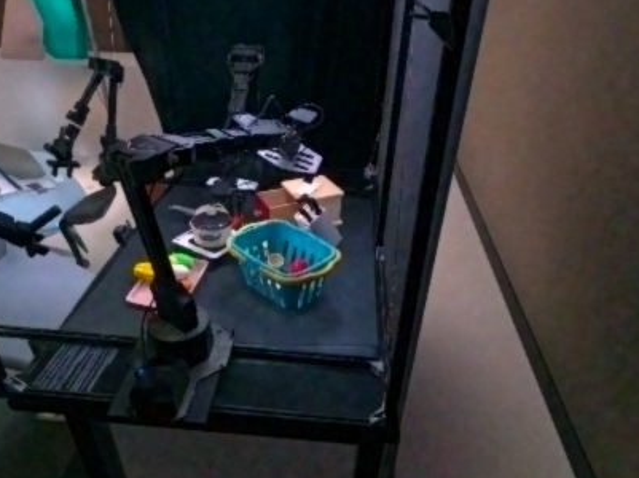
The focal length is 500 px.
> I'd like to know which is nearer the camera: the white toy stove located at (206, 254) or the point at (603, 29).
(A) the white toy stove located at (206, 254)
(B) the point at (603, 29)
(A) the white toy stove located at (206, 254)
> Please compare the point at (45, 387) and the teal basket located at (258, 233) and say which is nearer to the camera.
(A) the point at (45, 387)
(B) the teal basket located at (258, 233)
(A) the point at (45, 387)
> Q: distance between the point at (45, 387) and the teal basket located at (258, 233)? A rough figure will do.
2 ft.
> What's the distance to the point at (561, 69) from the camera position?
(A) 7 ft
(B) 2 ft
(C) 4 ft
(D) 13 ft
(A) 7 ft
> Find the distance between the point at (622, 368) and the camera. A rough figure will do.
5 ft.
> How far back from the lens is the point at (411, 164)?
(A) 2 ft
(B) 6 ft
(C) 3 ft
(D) 1 ft
(C) 3 ft
> Camera-to-point at (273, 346) range?
(A) 4 ft
(B) 8 ft
(C) 2 ft
(D) 16 ft
(A) 4 ft
